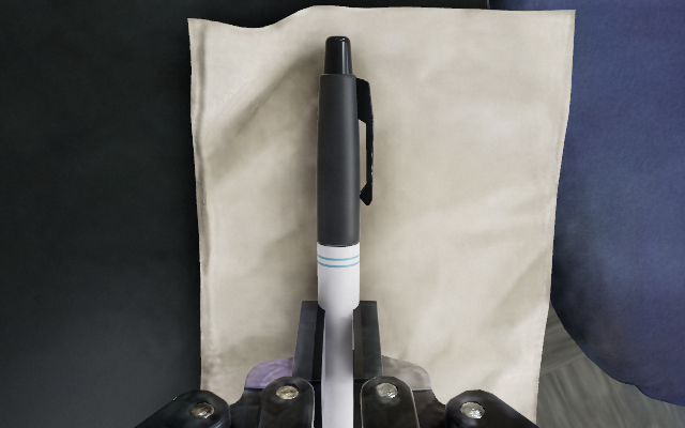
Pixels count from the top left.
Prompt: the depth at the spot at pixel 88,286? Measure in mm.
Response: 187 millimeters

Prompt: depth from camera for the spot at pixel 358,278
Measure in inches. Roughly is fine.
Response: 7 inches

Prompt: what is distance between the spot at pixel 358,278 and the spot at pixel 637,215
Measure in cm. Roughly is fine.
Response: 33 centimeters

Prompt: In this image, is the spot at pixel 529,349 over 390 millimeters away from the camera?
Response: no

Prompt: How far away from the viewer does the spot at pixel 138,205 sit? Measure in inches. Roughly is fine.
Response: 7 inches

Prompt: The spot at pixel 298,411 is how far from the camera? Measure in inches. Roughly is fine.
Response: 5 inches

